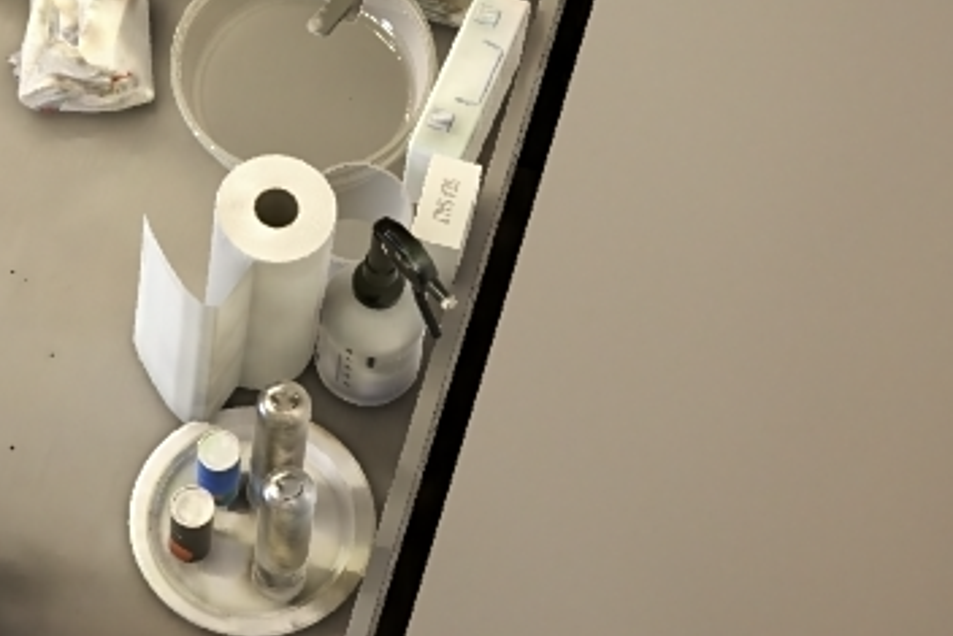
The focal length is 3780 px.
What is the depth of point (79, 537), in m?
3.550
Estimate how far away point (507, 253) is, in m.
4.751
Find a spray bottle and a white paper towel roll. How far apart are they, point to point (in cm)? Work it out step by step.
Spray bottle: pixel (369, 320), depth ≈ 350.8 cm
White paper towel roll: pixel (185, 358), depth ≈ 349.5 cm
Offset across the image ≈ 17.4 cm
Depth offset = 350.8 - 349.5 = 1.3 cm
Straight-line distance = sqrt(offset across the image^2 + depth offset^2) = sqrt(17.4^2 + 1.3^2) = 17.4 cm
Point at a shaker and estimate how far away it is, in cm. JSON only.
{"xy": [198, 510], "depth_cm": 347.4}
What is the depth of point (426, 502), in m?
4.578
